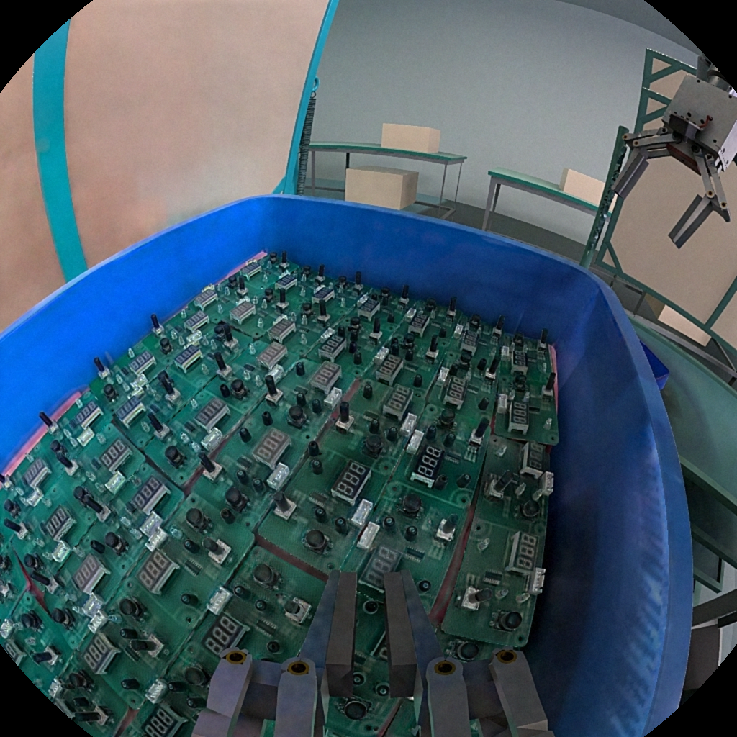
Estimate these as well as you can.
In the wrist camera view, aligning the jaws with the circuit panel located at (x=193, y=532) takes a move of 10.1 centimetres to the left and 1.2 centimetres up.
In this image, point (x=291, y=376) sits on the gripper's left.
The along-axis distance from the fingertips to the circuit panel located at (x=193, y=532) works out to 2.1 centimetres.
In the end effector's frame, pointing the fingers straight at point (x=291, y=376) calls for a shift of 6.1 centimetres to the left and 10.9 centimetres up.
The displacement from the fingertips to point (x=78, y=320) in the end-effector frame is 24.7 centimetres to the left, 15.0 centimetres up and 5.0 centimetres forward.
